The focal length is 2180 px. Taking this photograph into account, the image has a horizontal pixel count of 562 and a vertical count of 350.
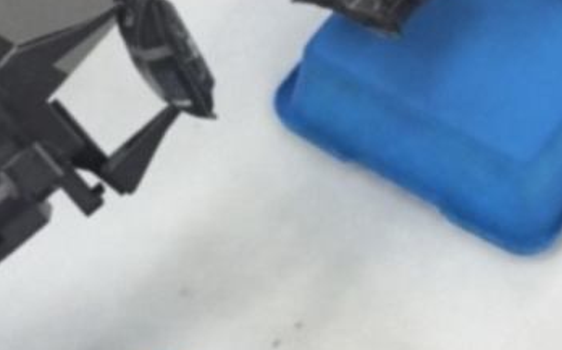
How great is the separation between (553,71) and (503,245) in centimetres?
12.7

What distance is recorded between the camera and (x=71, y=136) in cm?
134.6

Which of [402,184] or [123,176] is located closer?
[123,176]

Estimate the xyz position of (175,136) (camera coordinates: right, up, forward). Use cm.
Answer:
(-7.8, 2.9, 160.8)

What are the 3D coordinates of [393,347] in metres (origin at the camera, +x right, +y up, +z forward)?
(0.077, -0.118, 1.501)

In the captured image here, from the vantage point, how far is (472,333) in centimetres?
150.3

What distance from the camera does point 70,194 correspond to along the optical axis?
4.439 ft

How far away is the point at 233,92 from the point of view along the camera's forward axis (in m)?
1.62

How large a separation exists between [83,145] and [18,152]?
5.5 centimetres

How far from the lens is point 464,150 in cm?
150.6

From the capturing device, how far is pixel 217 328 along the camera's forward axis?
4.982ft

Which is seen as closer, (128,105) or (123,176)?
(123,176)

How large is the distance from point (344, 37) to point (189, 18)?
0.17 meters

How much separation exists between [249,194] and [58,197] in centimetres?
13.9

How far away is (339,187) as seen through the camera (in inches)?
61.96

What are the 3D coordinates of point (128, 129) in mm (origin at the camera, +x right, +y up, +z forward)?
(-113, 33, 1613)

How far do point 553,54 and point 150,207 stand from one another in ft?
1.01

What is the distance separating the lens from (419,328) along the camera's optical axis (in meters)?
1.51

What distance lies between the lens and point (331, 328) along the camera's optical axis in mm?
1512

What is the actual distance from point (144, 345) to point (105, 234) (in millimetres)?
96
